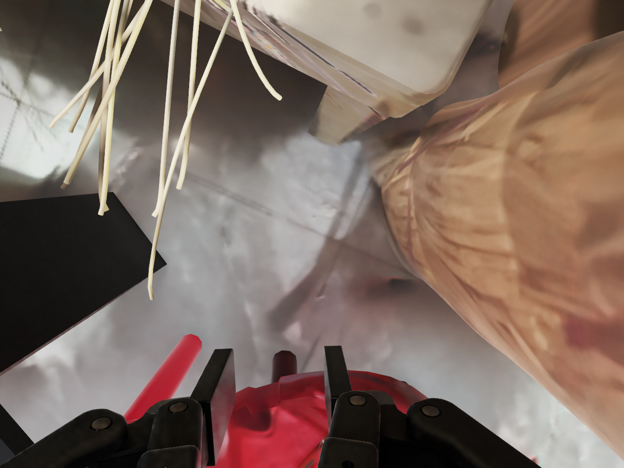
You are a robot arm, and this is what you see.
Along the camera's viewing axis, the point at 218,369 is 5 inches out.
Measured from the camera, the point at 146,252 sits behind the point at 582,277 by 15 inches.
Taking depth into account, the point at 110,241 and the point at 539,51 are 22 inches apart.
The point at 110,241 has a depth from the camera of 20 inches.
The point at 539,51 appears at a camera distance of 18 inches.
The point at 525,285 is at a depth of 9 inches.
